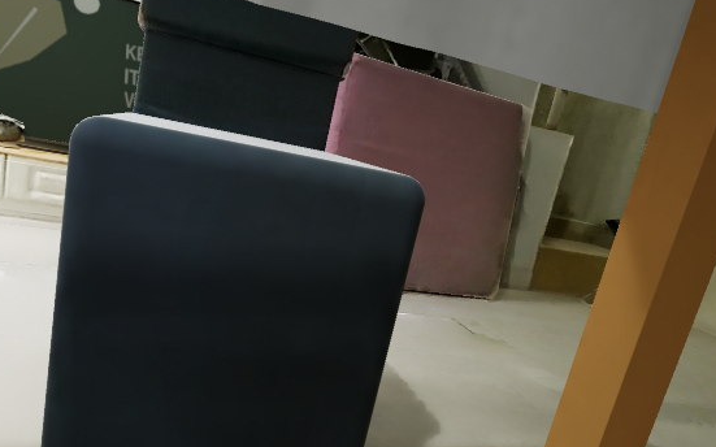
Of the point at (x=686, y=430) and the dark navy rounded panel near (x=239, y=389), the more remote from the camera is the point at (x=686, y=430).
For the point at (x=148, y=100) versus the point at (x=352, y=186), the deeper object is the point at (x=148, y=100).
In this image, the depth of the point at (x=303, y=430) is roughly 0.625 meters.
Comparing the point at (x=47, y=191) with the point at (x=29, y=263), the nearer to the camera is the point at (x=29, y=263).
